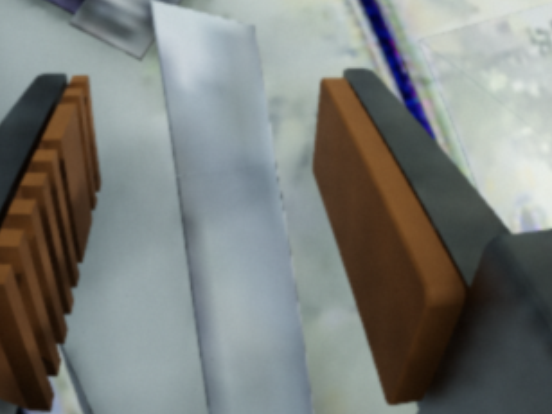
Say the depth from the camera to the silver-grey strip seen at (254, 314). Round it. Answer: 0.08 m
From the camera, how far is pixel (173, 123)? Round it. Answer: 0.08 m
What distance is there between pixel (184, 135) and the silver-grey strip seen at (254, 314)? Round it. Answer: 0.03 m
